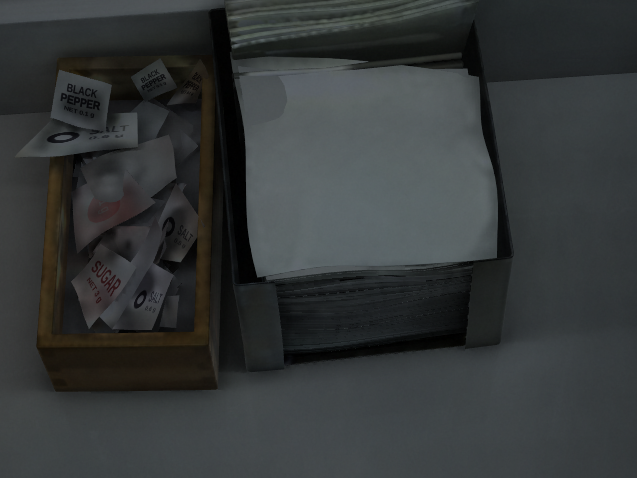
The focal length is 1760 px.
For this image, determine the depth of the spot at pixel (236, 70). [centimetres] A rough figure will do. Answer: 92 cm
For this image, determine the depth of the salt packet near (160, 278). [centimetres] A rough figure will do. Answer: 92 cm
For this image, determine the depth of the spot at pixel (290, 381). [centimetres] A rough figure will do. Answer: 96 cm
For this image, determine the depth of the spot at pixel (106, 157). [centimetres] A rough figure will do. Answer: 96 cm
